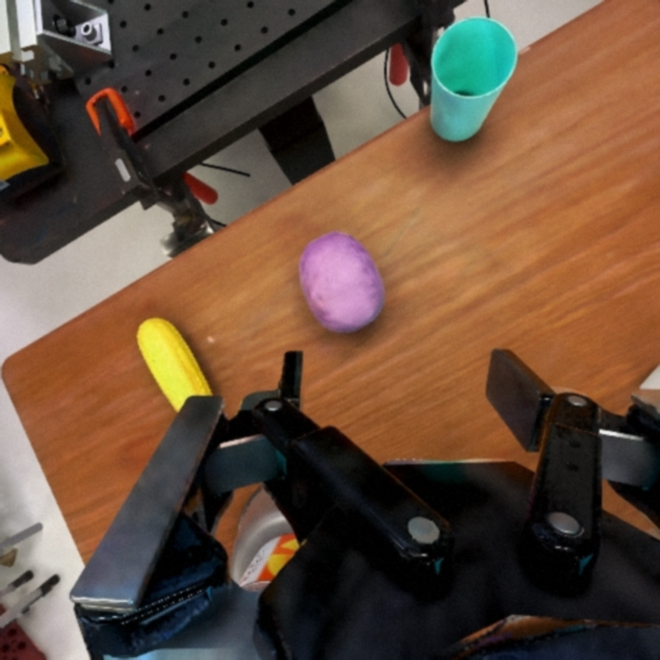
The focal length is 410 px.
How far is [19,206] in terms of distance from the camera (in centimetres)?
37.9

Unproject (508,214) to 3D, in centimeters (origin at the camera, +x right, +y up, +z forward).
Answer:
(13.1, 8.5, 30.4)

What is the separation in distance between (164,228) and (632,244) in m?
1.133

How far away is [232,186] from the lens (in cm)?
114.1

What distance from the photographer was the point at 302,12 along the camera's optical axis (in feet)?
1.083

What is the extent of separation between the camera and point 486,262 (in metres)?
0.306

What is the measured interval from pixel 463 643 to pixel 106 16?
1.550 feet

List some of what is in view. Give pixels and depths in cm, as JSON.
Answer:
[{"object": "clamp", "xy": [117, 138], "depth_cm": 32.8}, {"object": "yellow corn", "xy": [177, 360], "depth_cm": 31.0}, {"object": "turquoise cup", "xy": [462, 93], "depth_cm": 30.9}, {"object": "purple rounded toy", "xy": [337, 259], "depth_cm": 26.5}]

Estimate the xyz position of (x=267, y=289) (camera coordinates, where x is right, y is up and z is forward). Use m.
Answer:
(-0.050, 0.032, 0.330)

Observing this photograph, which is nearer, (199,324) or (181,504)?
(181,504)

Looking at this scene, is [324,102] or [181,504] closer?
[181,504]

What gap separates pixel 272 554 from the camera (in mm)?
247

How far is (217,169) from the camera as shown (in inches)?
45.24

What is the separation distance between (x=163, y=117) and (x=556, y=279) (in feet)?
1.116

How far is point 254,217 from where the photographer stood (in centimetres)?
33.3

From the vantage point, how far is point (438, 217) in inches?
12.26

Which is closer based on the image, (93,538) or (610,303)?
(610,303)

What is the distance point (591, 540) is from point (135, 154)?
38.2 centimetres
